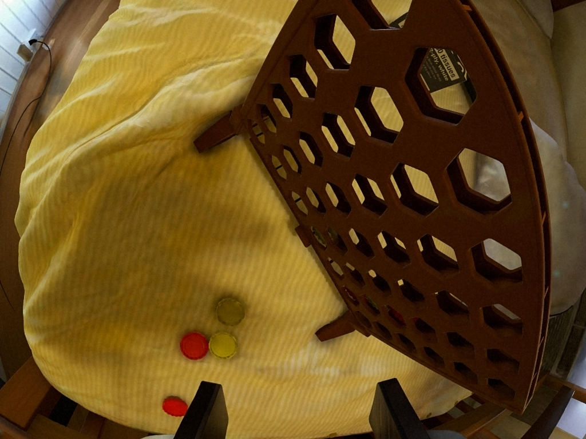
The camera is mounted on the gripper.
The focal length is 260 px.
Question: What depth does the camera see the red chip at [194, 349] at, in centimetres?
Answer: 23.8 cm

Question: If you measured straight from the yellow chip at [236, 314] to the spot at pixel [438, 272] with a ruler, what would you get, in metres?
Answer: 0.214 m

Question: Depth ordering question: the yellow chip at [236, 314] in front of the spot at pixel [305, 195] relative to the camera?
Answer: no

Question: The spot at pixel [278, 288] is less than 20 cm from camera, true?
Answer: no

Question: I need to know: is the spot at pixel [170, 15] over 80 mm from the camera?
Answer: yes

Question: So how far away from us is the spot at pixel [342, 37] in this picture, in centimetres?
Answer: 27.5 cm

